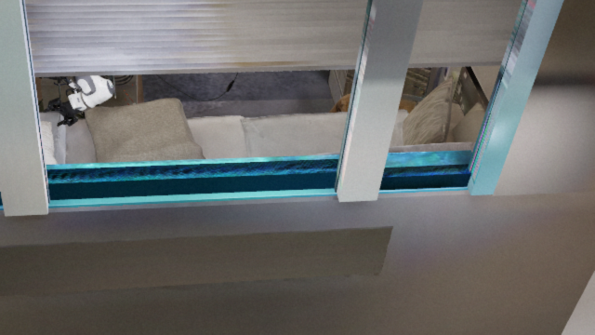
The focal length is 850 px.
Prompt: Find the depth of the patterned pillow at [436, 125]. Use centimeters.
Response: 390

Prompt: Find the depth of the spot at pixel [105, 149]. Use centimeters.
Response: 385

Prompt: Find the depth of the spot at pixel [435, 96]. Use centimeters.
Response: 405

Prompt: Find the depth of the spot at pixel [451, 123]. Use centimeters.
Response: 434

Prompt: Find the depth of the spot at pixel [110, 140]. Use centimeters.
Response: 390

